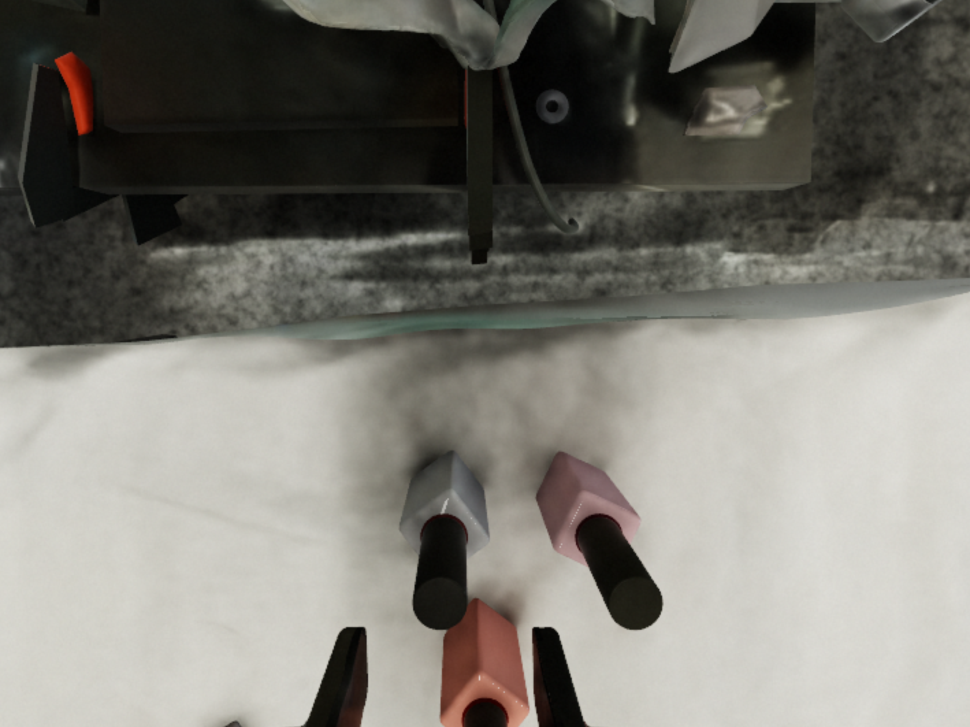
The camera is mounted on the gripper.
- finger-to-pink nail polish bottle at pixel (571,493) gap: 2.8 inches.
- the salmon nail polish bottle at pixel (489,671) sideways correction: Right 0.6 inches.
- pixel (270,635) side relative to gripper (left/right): Left.
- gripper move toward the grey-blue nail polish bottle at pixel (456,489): Right 0.1 inches / up 1.0 inches / forward 1.8 inches.
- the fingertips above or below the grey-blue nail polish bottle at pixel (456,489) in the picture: Below.
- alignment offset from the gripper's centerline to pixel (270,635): Left 3.5 inches / down 2.6 inches.
